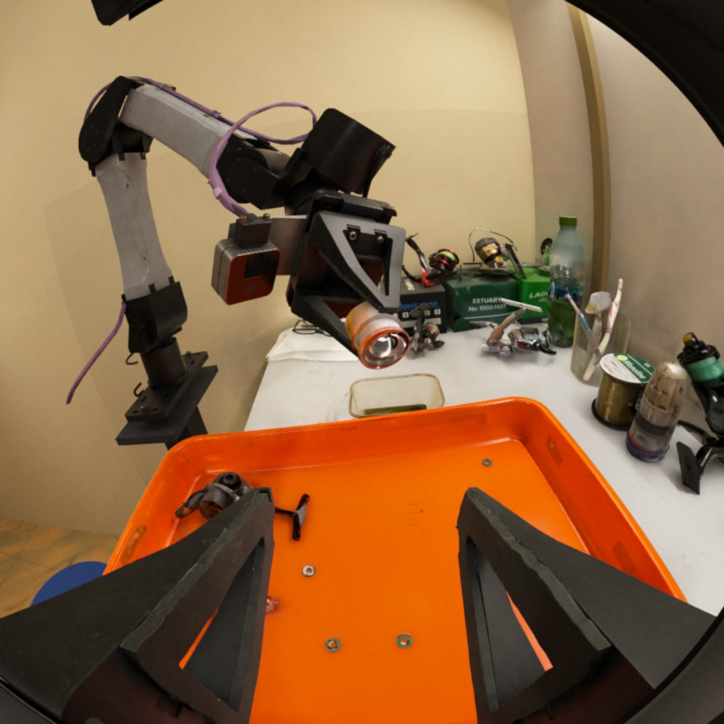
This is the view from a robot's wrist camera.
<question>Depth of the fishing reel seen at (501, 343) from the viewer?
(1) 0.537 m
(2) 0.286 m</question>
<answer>1</answer>
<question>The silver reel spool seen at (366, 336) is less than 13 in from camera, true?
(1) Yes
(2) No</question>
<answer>1</answer>
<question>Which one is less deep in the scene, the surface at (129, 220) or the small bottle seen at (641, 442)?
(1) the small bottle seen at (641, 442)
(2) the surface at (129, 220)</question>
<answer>1</answer>
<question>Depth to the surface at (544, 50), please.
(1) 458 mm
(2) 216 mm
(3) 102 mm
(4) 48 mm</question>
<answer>1</answer>
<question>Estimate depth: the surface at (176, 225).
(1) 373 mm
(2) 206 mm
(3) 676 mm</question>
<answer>3</answer>
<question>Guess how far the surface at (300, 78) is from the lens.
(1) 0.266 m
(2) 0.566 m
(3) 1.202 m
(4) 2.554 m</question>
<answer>2</answer>
